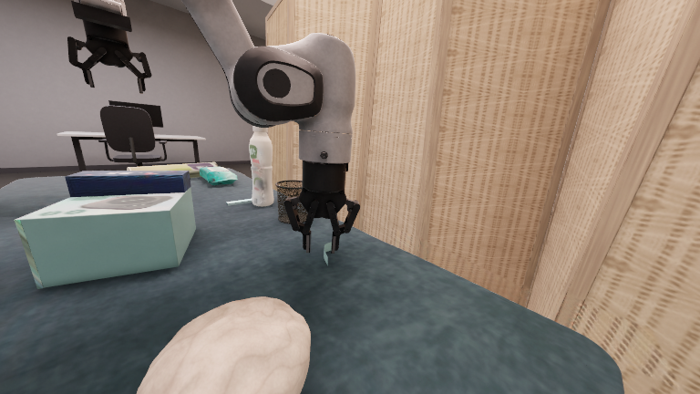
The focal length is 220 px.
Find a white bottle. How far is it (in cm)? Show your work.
Location: (258, 162)
Edge pixels: (260, 131), (261, 205)
Apparent size = √((261 − 260)² + (205 − 131)²) = 74 px
True size ≈ 22.0 cm
Distance from the camera = focal length × true size ÷ apparent size = 220 × 22.0 ÷ 74 = 65.4 cm
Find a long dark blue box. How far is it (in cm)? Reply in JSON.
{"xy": [143, 183], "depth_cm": 41.2}
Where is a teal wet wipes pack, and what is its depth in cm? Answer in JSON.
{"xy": [220, 176], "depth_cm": 88.9}
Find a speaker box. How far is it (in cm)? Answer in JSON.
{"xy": [147, 240], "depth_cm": 34.9}
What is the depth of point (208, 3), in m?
0.311
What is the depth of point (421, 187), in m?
0.971
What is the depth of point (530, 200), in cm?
92.3
